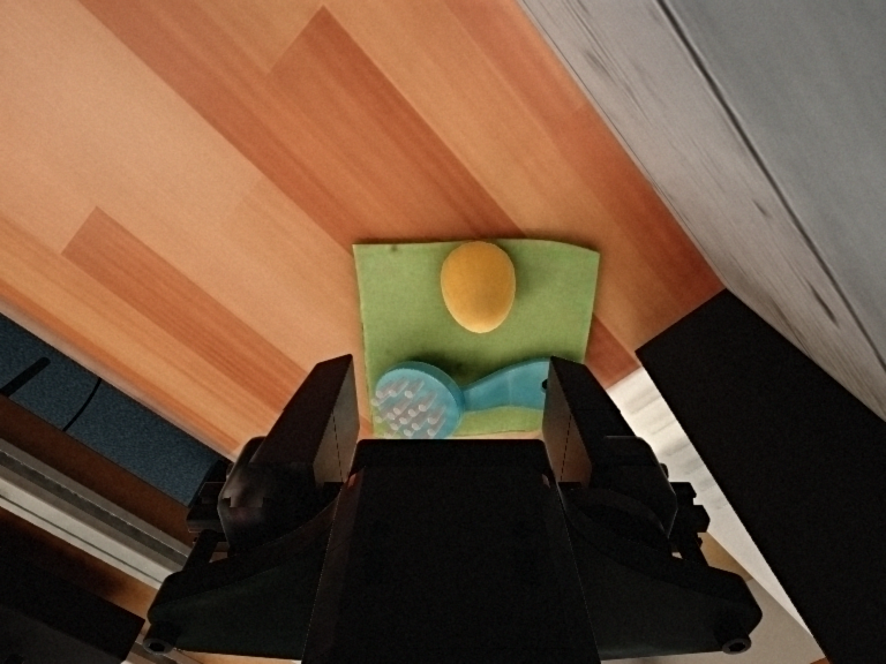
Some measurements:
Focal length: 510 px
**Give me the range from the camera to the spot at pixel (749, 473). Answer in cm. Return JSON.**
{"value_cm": 16.9}

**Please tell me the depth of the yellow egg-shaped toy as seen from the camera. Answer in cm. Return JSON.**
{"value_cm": 20.0}

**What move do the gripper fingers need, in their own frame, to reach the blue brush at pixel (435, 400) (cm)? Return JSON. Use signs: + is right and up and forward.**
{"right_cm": -0.4, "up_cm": -5.8, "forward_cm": 7.1}

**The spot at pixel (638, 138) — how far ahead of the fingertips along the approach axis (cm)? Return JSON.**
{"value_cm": 5.9}

